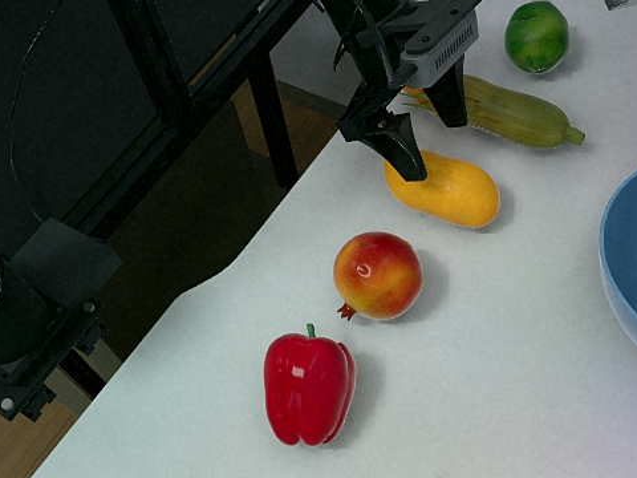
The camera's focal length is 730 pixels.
* **estimated depth of the corn cob located at (482, 106):** 29 inches
* **the green fruit located at (532, 49) / the red bell pepper located at (316, 404) distance:** 17 inches
* **the red bell pepper located at (316, 404)/the green fruit located at (532, 49) closer to camera:** the red bell pepper
* **depth of the red fruit located at (370, 268):** 24 inches
* **farther from lens, the spot at (311, 425) or the spot at (222, 122):** the spot at (222, 122)
* **the spot at (193, 68) z-depth:** 33 inches
* **the spot at (137, 109) depth:** 32 inches
* **the corn cob located at (482, 106)–the spot at (28, 401) distance:** 20 inches
